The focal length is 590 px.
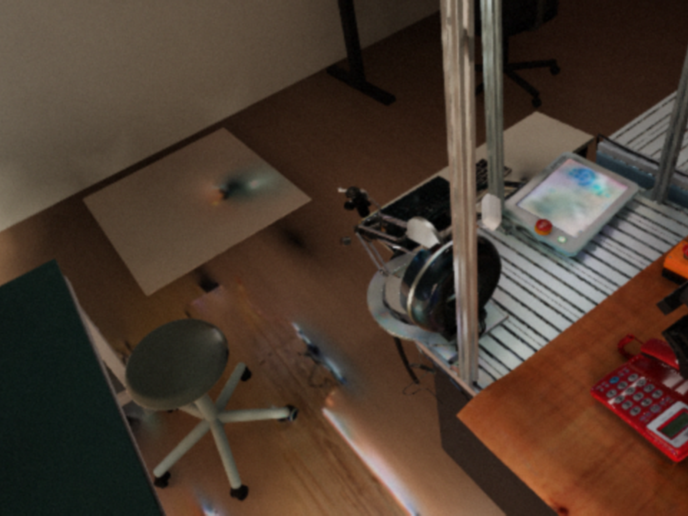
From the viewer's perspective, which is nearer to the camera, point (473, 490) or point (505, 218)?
point (505, 218)

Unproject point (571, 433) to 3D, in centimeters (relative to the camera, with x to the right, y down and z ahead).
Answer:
(45.3, 35.0, 117.5)

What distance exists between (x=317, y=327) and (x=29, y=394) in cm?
118.1

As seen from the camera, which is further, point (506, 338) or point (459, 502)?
point (459, 502)

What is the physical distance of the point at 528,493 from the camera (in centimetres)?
148.0

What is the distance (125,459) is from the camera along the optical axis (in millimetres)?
1309

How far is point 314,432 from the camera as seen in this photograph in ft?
6.939

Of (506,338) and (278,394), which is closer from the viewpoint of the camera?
(506,338)

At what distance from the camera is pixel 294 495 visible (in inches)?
77.35

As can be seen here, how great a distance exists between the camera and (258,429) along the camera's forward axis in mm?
2162

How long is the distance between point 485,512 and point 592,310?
814 mm

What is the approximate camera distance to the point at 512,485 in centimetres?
153.9

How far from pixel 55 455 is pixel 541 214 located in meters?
1.317

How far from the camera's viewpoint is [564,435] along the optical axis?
3.858 ft

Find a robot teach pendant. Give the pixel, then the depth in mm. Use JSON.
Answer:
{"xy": [568, 199], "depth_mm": 1571}

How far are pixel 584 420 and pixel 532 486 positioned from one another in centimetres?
17.6

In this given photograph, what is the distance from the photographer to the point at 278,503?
1.953 m

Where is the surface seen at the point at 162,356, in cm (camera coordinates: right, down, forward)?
(-56.0, 30.4, 182.9)
